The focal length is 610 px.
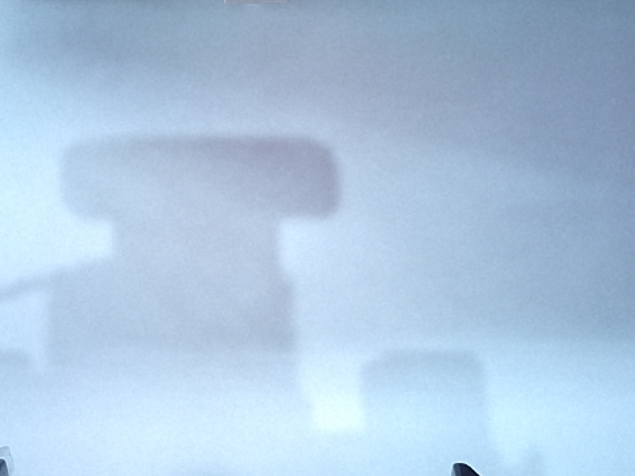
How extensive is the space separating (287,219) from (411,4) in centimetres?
8.7

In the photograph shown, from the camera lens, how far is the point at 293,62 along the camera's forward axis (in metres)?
0.201

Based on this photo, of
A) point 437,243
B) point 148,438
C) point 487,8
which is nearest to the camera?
point 148,438

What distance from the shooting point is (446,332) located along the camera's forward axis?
0.180m

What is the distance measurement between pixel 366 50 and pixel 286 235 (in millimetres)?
69

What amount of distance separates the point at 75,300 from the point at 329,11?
0.125 metres

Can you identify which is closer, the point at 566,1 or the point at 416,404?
the point at 416,404

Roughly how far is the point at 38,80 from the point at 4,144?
2.4cm

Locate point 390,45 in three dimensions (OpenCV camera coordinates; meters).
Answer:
(0.024, -0.064, 0.206)

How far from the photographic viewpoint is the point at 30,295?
173 millimetres

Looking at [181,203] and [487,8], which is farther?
[487,8]

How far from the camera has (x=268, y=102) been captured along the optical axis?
0.196m

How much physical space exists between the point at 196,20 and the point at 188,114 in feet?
0.113

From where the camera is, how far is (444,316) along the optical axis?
182 mm

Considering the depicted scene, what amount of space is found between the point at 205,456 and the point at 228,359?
0.027 metres

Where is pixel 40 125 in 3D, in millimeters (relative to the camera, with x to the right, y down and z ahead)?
(-87, -36, 188)

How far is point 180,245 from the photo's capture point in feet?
0.593

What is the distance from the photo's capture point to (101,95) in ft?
0.631

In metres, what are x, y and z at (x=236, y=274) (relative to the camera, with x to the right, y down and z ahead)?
(-0.024, 0.011, 0.180)

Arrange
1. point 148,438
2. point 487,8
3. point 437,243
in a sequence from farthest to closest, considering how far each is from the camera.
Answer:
point 487,8, point 437,243, point 148,438

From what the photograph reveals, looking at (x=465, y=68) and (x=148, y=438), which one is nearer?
(x=148, y=438)

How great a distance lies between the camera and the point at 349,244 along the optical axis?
0.608ft

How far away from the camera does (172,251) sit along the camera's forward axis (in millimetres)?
180
